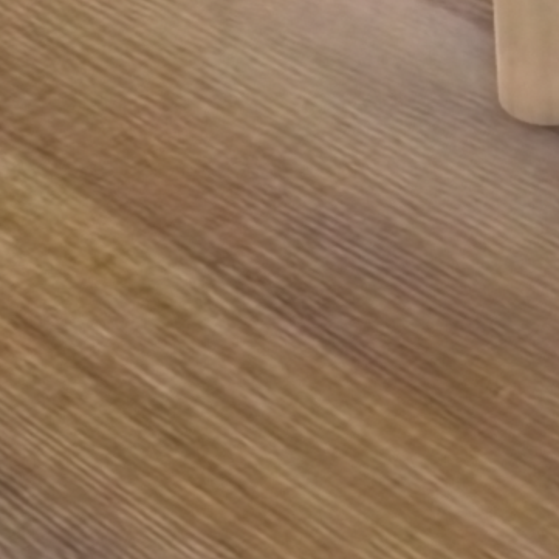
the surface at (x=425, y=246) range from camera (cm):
54.2
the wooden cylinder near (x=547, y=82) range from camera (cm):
56.5
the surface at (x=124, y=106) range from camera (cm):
60.5
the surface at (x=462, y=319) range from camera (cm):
51.9
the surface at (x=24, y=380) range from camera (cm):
52.1
